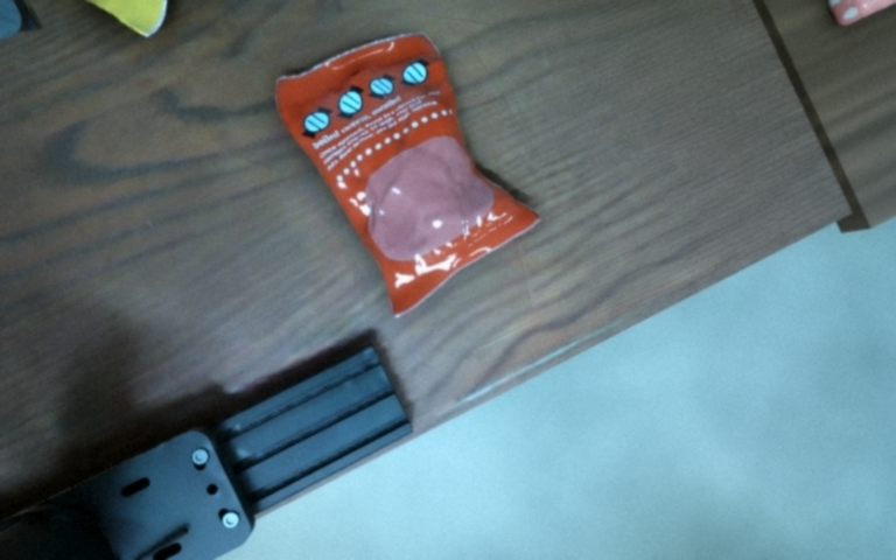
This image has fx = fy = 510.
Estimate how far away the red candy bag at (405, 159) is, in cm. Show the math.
Real size ≈ 15.6 cm
Edge pixels: (344, 52), (466, 266)
Size in the image = √((466 − 344)² + (266 − 52)²) = 246 px
Depth = focal length × real size / size in the image = 510 × 15.6 / 246 = 32.3 cm
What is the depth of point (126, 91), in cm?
32.4
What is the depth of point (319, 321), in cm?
33.1
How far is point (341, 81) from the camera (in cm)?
32.4
